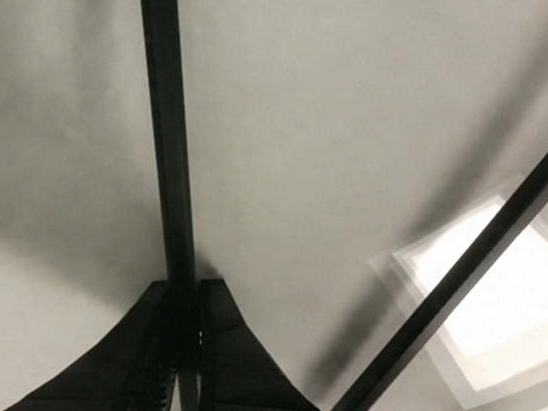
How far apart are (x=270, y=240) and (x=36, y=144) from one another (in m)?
0.06

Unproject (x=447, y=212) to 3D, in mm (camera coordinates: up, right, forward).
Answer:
(-1, 39, 97)

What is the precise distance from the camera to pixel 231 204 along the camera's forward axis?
0.288 feet

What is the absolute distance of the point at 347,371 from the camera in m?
0.13

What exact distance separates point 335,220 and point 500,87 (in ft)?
0.14

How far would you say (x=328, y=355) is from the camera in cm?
12.4

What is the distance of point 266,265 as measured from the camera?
9.9 cm

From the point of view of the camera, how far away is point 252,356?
0.222 ft

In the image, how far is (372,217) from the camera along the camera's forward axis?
3.73 inches

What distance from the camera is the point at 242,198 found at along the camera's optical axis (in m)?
0.09

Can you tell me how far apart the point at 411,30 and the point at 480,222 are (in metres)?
0.05

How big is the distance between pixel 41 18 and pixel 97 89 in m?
0.01

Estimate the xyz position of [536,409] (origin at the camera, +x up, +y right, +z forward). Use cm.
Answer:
(-7.2, 9.0, 15.6)

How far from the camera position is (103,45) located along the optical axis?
6.3cm

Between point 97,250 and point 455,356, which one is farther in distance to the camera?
point 455,356

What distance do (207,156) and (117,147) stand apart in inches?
0.74

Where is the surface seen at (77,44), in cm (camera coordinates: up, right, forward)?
(2.8, -3.4, 6.2)

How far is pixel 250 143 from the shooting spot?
0.08m

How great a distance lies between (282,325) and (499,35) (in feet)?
0.28
